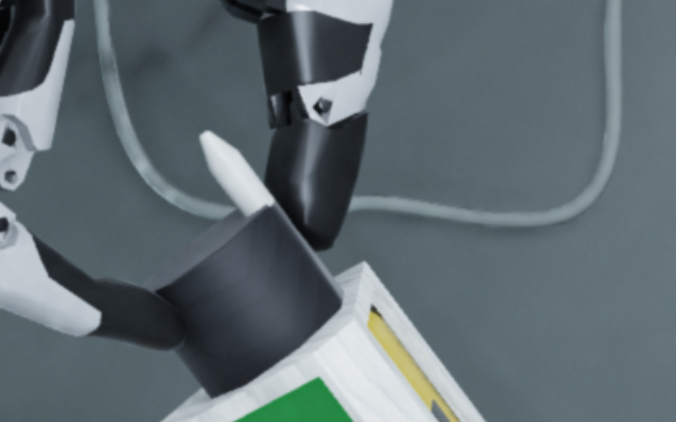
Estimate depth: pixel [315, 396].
about 29 in
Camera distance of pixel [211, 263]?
about 29 in
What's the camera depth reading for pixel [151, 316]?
about 29 in
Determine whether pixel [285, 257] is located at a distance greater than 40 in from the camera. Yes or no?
no
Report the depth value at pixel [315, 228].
about 30 in
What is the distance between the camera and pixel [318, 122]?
about 30 in
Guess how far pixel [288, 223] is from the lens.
about 30 in
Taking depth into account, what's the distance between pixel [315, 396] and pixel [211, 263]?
about 1 in
